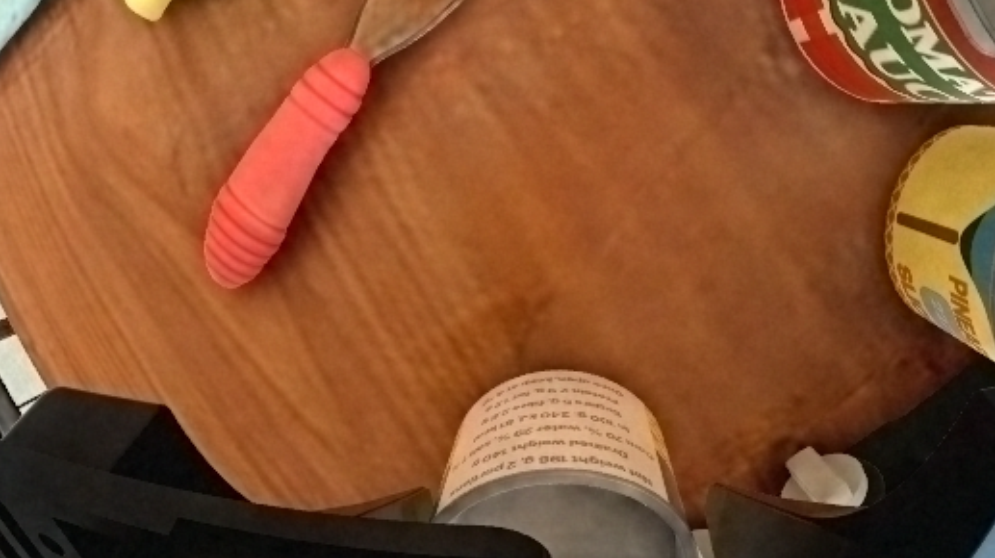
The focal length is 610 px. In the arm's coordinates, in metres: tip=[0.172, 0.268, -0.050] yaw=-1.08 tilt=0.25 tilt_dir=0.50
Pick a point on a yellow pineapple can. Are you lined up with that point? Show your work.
Yellow pineapple can: at (945, 253)
Where the gripper would land: (569, 455)
Offset right in the image ≈ 0.097 m
Offset up in the image ≈ 0.066 m
Image right, in the arm's axes = (cos(yaw), sin(yaw)) = (cos(-1.08), sin(-1.08)) = (0.471, -0.882)
Image up, in the arm's axes = (-sin(yaw), cos(yaw)) = (0.882, 0.471)
Move = offset right * image right + offset up * image up = 0.097 * (0.471, -0.882) + 0.066 * (0.882, 0.471) = (0.104, -0.054) m
Goal = tip + move = (0.172, 0.268) + (0.104, -0.054) = (0.276, 0.214) m
Length of the move = sqrt(0.104^2 + (-0.054)^2) = 0.117 m
Lined up (within 0.02 m)? 0.117 >= 0.02, so no
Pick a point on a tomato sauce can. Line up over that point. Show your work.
Tomato sauce can: at (872, 16)
Where the gripper would land: (569, 455)
Offset right in the image ≈ 0.065 m
Offset up in the image ≈ 0.122 m
Image right, in the arm's axes = (cos(yaw), sin(yaw)) = (cos(-1.08), sin(-1.08)) = (0.471, -0.882)
Image up, in the arm's axes = (-sin(yaw), cos(yaw)) = (0.882, 0.471)
Move = offset right * image right + offset up * image up = 0.065 * (0.471, -0.882) + 0.122 * (0.882, 0.471) = (0.138, 0.000) m
Goal = tip + move = (0.172, 0.268) + (0.138, 0.000) = (0.310, 0.268) m
Length of the move = sqrt(0.138^2 + 0.000^2) = 0.138 m
Lined up before the move (within 0.02 m)? 0.138 >= 0.02, so no
